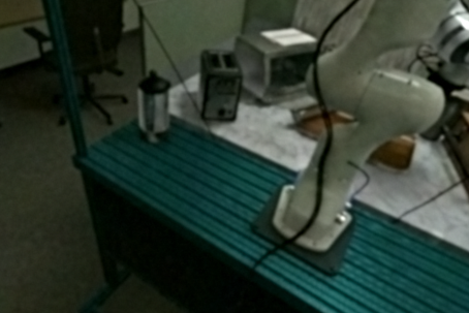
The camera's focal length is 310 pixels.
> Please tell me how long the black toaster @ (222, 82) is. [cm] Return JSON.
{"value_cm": 27.1}
